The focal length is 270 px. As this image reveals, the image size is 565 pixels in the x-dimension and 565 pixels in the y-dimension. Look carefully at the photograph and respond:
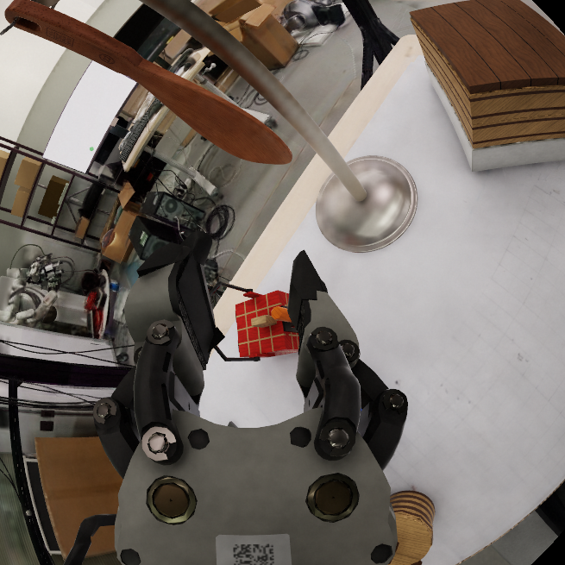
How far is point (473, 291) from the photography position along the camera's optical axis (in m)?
0.24

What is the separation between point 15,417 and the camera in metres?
0.53

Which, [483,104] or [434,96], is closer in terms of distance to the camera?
[483,104]

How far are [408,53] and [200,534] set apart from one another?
65.7 cm

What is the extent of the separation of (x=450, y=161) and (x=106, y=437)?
403mm

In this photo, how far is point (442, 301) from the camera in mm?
262

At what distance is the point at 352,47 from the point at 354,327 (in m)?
1.90

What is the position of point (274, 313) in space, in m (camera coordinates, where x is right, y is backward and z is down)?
(-0.008, -0.272, 0.032)

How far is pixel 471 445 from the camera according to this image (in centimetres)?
20.1

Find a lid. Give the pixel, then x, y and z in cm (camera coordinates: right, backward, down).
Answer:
[478, 75], at (17.9, -14.2, -18.2)

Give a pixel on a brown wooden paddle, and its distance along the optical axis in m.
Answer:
[240, 130], 0.162 m

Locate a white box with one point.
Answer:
(525, 152)

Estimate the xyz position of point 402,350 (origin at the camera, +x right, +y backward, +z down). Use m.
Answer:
(0.137, -0.277, 0.077)

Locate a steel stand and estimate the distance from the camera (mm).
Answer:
(355, 223), 330 mm

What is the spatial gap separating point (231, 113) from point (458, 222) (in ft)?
0.89

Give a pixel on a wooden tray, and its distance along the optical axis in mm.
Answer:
(498, 103), 152 mm

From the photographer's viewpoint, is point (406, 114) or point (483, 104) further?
point (406, 114)

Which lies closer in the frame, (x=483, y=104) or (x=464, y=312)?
(x=483, y=104)

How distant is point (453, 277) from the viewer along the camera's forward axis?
0.849 feet

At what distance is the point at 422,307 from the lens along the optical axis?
0.27 m

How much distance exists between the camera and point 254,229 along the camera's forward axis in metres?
1.37

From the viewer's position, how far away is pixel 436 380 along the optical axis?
0.806 feet
